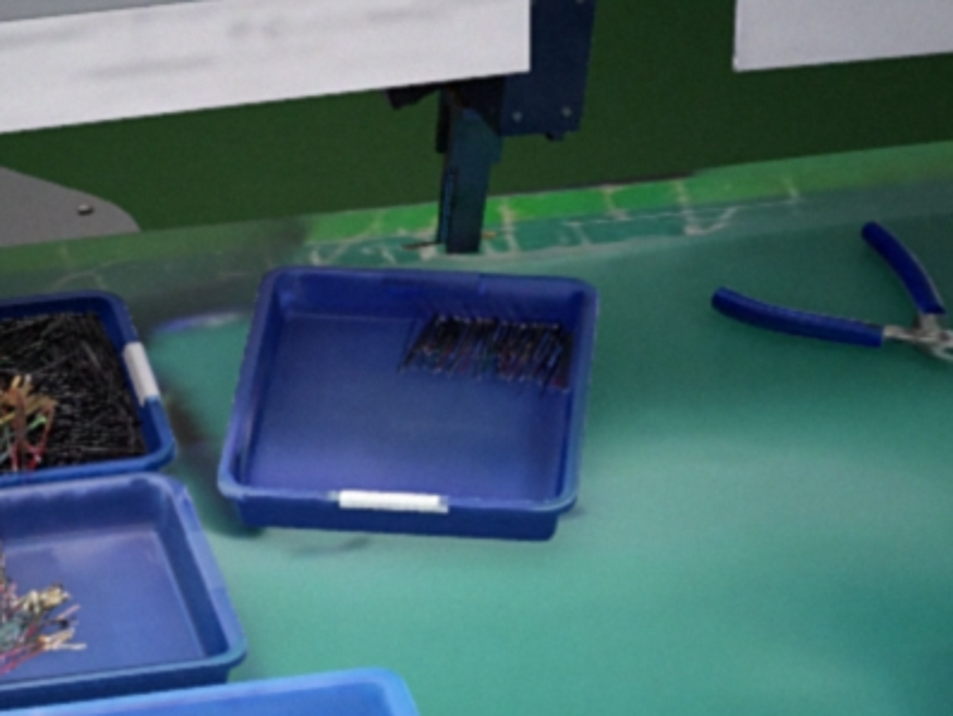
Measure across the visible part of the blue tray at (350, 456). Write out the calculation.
True size ≈ 16.9 cm
Opposite edges: (234, 392), (586, 411)
Size in pixels = √((586 - 234)² + (411 - 392)²) = 353 px
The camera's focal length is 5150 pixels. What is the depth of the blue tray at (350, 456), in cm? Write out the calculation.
Depth = focal length · true size / size in pixels = 5150 · 16.9 / 353 = 246.6 cm
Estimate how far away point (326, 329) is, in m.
2.56
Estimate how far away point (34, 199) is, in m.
3.38
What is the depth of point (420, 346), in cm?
254.1
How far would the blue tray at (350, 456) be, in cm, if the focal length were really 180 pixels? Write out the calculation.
Depth = focal length · true size / size in pixels = 180 · 16.9 / 353 = 8.6 cm
